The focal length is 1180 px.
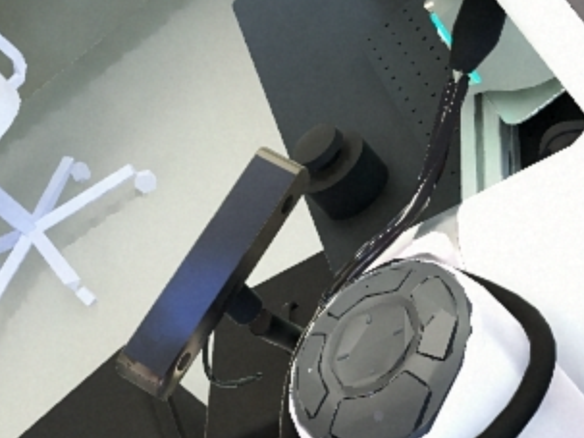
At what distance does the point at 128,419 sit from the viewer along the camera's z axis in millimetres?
1999

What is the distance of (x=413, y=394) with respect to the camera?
0.352m

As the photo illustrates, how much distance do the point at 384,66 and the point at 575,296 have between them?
89.4cm

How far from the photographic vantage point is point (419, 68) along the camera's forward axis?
1.242 meters

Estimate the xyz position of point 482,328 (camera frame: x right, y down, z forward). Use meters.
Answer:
(0.058, 0.033, 0.358)

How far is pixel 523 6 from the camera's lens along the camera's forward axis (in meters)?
0.421

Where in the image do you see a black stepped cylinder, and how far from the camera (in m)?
[359, 180], 1.145 m

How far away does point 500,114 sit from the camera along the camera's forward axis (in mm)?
1029

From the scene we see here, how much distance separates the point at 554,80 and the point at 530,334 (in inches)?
26.41

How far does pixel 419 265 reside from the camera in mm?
387

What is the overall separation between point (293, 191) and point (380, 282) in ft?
1.221

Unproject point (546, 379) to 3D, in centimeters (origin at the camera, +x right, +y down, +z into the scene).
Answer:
(7.7, 4.9, 35.8)

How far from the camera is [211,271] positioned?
2.399ft

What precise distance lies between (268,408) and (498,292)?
152.9cm

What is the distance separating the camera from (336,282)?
45.7 cm
